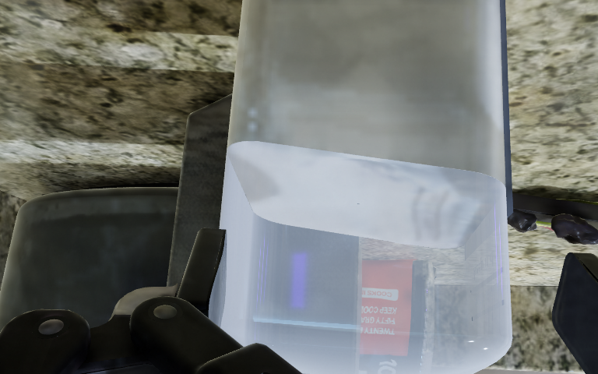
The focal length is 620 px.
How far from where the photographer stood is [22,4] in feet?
0.799

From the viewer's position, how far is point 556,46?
0.817 feet

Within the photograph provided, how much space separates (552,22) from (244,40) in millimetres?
126

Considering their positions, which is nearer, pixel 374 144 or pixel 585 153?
pixel 374 144

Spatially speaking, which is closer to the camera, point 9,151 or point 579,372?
point 9,151

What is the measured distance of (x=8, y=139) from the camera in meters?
0.392

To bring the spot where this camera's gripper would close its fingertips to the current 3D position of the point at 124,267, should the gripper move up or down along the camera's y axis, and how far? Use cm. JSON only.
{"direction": "down", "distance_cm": 3.5}

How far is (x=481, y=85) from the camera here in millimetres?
163

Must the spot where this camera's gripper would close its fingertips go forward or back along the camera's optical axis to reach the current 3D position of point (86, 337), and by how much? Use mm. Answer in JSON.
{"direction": "back", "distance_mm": 66}

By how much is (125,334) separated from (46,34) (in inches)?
7.57

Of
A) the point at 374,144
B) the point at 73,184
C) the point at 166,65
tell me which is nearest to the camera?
the point at 374,144

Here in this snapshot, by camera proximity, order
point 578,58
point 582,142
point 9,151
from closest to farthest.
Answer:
point 578,58
point 582,142
point 9,151

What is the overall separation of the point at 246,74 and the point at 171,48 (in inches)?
4.37

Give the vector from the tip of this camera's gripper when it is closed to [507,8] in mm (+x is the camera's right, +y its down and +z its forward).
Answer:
(51, -82, 54)

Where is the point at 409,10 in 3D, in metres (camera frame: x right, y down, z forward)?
(0.031, -0.049, 0.171)

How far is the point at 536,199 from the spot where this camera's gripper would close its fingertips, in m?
0.284

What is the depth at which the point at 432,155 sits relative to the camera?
0.516ft

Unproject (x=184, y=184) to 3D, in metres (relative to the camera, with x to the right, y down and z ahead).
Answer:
(-0.057, -0.001, 0.312)

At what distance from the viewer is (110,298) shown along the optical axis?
0.402m

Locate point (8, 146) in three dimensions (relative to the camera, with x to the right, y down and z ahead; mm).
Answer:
(-190, -26, 406)

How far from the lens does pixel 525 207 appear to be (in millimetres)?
419

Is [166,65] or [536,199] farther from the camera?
[536,199]

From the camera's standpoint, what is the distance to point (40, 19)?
25.3 cm

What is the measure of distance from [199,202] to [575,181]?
25.0 centimetres

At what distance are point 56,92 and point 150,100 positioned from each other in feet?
0.158

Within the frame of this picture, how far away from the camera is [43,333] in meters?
0.104
